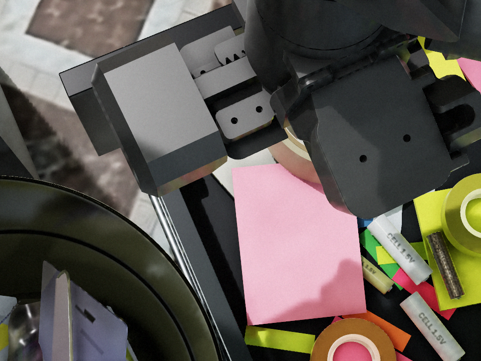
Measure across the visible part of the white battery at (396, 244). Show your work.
Actual size ≈ 5.0 cm
Edge pixels: (374, 219), (426, 279)
Size in the image = √((426 - 374)² + (279 - 219)²) = 79 px
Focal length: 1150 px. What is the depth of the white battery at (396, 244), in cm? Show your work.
Distance from the camera = focal length × actual size / size in the image = 1150 × 5.0 / 79 = 72.8 cm
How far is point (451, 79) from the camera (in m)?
0.470
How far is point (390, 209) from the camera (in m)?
0.465
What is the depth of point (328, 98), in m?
0.457
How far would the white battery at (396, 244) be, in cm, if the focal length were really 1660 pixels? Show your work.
Distance from the camera = focal length × actual size / size in the image = 1660 × 5.0 / 79 = 105.1 cm
